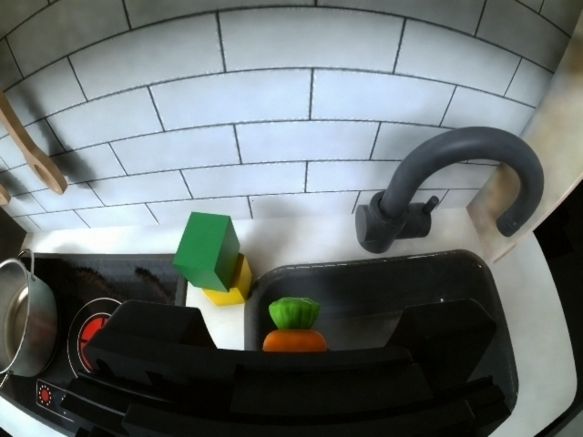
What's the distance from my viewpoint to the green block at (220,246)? 145 mm
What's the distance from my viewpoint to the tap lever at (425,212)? 201 mm
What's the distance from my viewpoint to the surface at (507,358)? 158 mm
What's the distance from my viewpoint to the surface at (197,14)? 97 mm
